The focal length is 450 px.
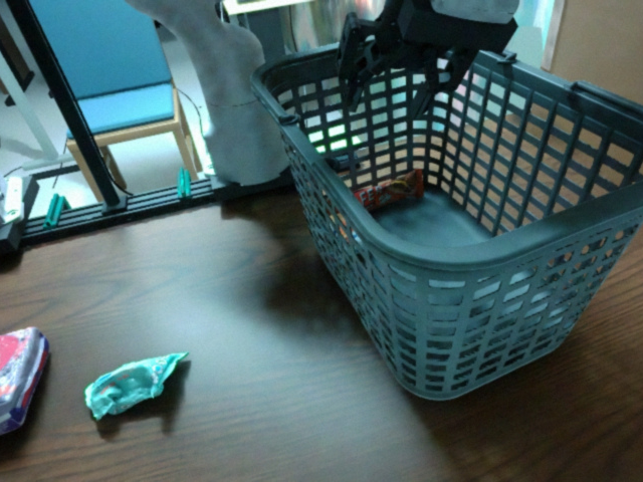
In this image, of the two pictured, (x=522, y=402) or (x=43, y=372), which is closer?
(x=522, y=402)

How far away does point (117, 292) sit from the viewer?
0.694 meters

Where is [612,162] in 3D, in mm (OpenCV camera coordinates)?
(284, -77, 423)

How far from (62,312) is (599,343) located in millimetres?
732

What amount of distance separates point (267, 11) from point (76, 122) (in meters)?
1.608

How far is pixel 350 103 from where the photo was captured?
1.624ft

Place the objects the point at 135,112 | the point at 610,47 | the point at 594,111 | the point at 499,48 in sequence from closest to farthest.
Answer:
the point at 499,48 → the point at 594,111 → the point at 610,47 → the point at 135,112

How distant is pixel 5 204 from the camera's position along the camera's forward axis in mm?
815

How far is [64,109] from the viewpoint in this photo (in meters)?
0.708

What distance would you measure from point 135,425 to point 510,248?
0.464 meters

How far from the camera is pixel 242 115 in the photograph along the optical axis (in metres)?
0.729

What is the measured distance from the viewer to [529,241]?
0.919 ft

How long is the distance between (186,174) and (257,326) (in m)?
0.405

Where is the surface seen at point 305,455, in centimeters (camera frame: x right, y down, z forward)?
(-1.6, 22.7, 47.4)

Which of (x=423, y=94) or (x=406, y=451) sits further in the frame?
(x=423, y=94)

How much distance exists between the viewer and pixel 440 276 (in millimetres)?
285

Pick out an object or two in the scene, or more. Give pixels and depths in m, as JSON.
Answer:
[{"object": "grey plastic basket", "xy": [439, 329], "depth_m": 0.540}, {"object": "chocolate wafer bar", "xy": [386, 192], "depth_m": 0.719}]

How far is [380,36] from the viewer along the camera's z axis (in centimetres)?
42.2
